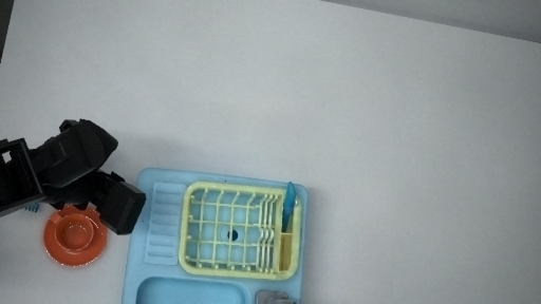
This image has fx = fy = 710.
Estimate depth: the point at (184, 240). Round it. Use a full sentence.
The image puts the point at (184, 240) at a depth of 107 cm.

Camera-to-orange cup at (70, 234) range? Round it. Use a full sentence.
The camera's distance to the orange cup at (70, 234) comes out to 114 cm.

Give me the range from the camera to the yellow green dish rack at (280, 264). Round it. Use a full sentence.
From the lens, the yellow green dish rack at (280, 264) is about 113 cm away.

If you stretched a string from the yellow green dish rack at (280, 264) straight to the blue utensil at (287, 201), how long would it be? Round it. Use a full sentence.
In the real scene, the yellow green dish rack at (280, 264) and the blue utensil at (287, 201) are separated by 11 cm, point to point.

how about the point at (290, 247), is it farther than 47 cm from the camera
Yep

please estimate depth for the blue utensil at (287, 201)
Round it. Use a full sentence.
The z-distance from the camera to the blue utensil at (287, 201) is 111 cm.

